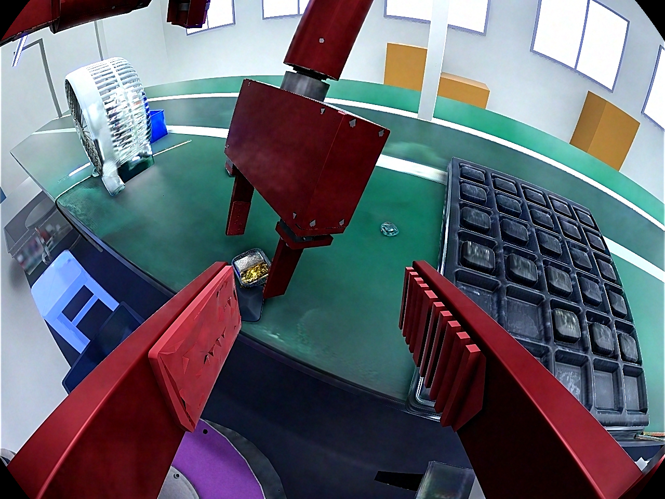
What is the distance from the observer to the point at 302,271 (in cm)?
29.0

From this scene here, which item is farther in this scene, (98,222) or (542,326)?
(98,222)

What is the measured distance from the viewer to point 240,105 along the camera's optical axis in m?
0.227

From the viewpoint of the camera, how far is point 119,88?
0.991 feet

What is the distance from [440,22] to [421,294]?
71.6cm

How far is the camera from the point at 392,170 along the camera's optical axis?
1.456ft

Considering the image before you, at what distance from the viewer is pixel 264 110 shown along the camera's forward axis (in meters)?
0.194

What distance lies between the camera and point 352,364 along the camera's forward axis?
0.220m

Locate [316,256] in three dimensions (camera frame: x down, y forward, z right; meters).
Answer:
(0.008, 0.305, -0.018)

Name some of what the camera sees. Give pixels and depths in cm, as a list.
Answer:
- white desk fan (87,102): 26.0 cm
- dark grey rounded block (519,265): 26.1 cm

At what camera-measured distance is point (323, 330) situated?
0.242 metres

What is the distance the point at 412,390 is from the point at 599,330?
9.62 inches

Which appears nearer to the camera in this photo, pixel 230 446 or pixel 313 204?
pixel 313 204

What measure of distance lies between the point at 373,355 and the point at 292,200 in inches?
5.88

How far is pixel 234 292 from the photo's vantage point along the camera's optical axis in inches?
2.94

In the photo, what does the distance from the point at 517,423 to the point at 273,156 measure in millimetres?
198

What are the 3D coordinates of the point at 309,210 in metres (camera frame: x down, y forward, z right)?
(-0.024, 0.165, -0.014)

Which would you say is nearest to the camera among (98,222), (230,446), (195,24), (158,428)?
(158,428)
